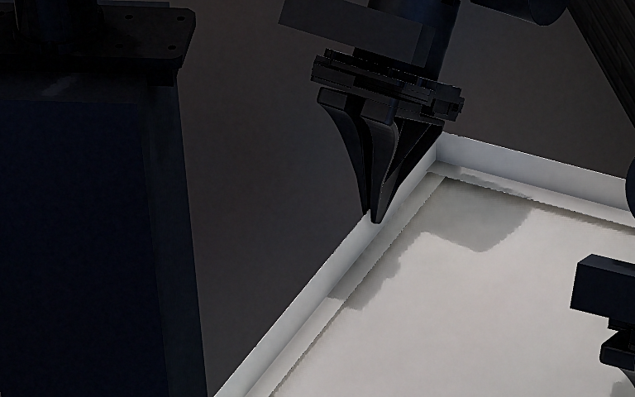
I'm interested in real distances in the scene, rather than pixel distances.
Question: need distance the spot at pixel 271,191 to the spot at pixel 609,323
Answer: roughly 1.68 meters

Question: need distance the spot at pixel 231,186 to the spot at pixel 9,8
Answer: roughly 1.16 meters

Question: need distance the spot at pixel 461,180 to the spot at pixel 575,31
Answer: roughly 1.63 meters

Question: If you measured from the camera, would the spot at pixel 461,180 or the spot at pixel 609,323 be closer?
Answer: Looks like the spot at pixel 609,323.

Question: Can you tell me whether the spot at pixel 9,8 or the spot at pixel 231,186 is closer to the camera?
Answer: The spot at pixel 9,8 is the nearer one.

